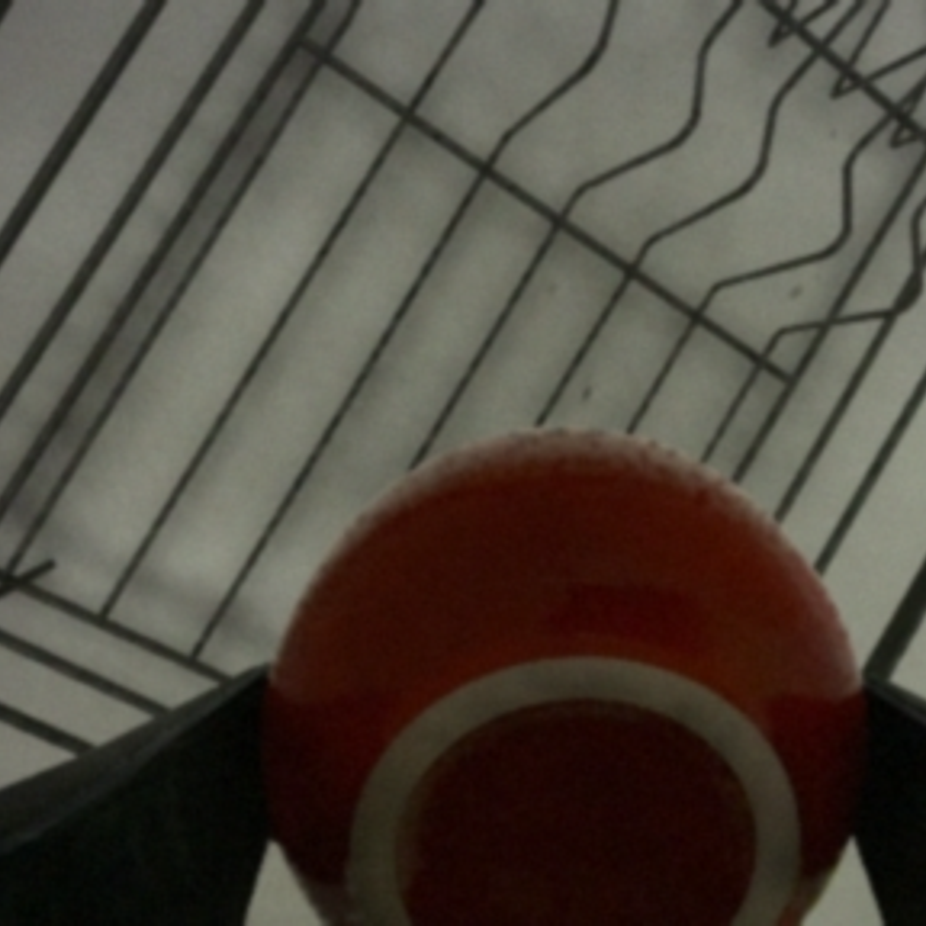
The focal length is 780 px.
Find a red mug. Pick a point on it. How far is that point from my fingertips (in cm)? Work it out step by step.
Where the fingertips would meet: at (561, 665), depth ≈ 11.2 cm
Red mug: at (525, 657), depth ≈ 8.2 cm
Forward = object depth - fingertip depth = 8.2 - 11.2 = -3.0 cm
Right of the fingertips ≈ -0.4 cm
Down from the fingertips ≈ -0.9 cm
Straight-line distance = sqrt(forward^2 + right^2 + down^2) = sqrt((-3.0)^2 + (-0.4)^2 + (-0.9)^2) = 3.2 cm
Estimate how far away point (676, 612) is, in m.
0.09
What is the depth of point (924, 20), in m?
0.33
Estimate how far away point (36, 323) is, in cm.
26.0
